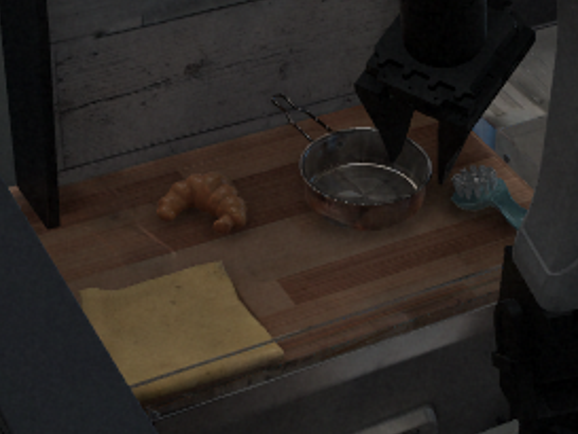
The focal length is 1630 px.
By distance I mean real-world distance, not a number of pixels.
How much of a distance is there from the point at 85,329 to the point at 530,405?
24.5 cm

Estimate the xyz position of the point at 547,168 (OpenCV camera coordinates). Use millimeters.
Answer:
(134, -25, 839)

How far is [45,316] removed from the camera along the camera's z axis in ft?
2.708

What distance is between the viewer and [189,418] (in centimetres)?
108.4

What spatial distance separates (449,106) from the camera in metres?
1.078

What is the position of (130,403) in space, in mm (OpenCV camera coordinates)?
(-75, 88, 776)

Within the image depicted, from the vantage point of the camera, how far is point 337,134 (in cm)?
122.2

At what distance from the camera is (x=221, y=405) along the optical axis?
1091mm

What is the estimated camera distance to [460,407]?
1213mm

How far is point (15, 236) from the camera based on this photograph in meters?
0.877

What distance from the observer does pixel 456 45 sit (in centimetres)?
106.4
